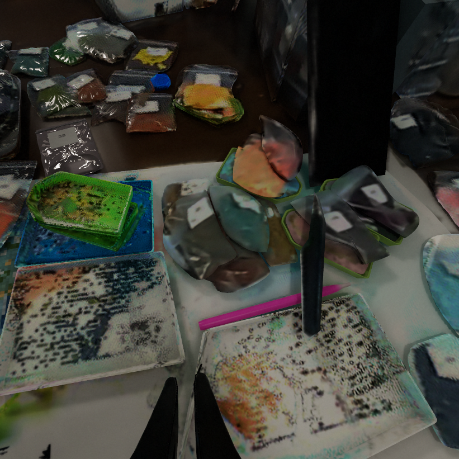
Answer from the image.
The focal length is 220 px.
State the up/down offset of the olive packet seen at (61, 103) from the gripper's pointing line in the gripper frame.
Answer: Up: 16 centimetres
In the wrist camera image, what side-to-side and up-down translation aligns the tool tip with the black slab seen at (361, 20)?
Answer: Right: 15 centimetres / up: 21 centimetres
Is it an upward or downward move in the gripper's image to point at point (9, 75)?
Answer: Up
